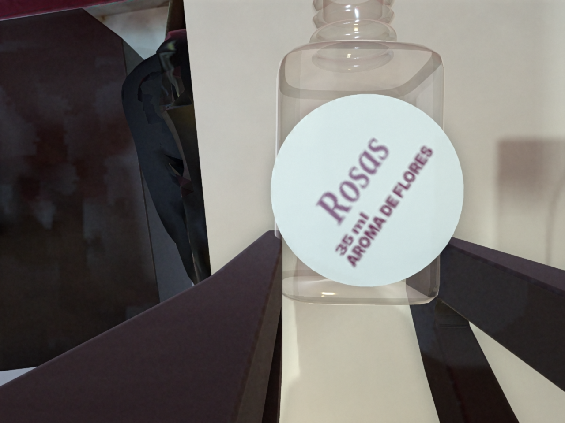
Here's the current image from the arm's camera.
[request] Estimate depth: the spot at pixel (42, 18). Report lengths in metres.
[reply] about 0.669 metres
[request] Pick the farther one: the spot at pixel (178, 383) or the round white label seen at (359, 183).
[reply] the round white label seen at (359, 183)
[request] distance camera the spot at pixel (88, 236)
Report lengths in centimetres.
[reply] about 67.2 centimetres
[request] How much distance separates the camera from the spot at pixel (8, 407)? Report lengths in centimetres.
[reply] about 1.9 centimetres
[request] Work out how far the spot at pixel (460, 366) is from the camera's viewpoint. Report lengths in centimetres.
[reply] about 6.1 centimetres
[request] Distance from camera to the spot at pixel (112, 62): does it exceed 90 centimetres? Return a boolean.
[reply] false
